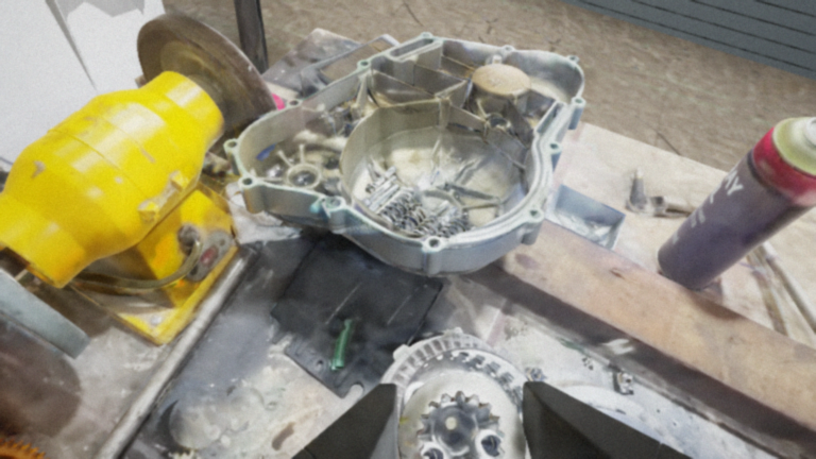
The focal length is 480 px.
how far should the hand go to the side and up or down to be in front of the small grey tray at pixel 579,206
right by 14 centimetres / up by 1 centimetre

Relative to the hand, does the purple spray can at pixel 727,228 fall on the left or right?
right

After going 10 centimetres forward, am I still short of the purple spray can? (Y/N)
Y

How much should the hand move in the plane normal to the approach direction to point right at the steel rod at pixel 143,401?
left by 19 centimetres / down by 11 centimetres

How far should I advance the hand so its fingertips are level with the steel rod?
20 centimetres

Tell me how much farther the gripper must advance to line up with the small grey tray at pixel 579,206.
33 centimetres

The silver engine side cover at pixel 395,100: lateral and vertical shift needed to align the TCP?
left by 2 centimetres / up by 10 centimetres

